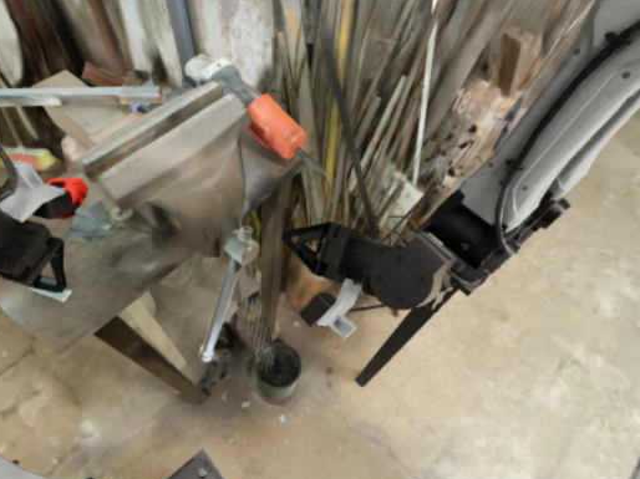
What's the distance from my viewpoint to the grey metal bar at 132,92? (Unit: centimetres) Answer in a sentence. The grey metal bar at 132,92 sits 54.4 cm from the camera.
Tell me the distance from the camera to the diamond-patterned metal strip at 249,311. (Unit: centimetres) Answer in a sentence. The photo places the diamond-patterned metal strip at 249,311 at a depth of 106.3 cm.
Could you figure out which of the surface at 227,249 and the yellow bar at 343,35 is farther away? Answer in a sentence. In this photo, of the surface at 227,249 and the yellow bar at 343,35, the more distant one is the yellow bar at 343,35.
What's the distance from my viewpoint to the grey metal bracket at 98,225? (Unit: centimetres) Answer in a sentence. Seen from the camera, the grey metal bracket at 98,225 lies at a depth of 53.1 cm.
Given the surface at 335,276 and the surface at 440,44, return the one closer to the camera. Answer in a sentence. Looking at the surface at 335,276 and the surface at 440,44, the camera sits closer to the surface at 335,276.
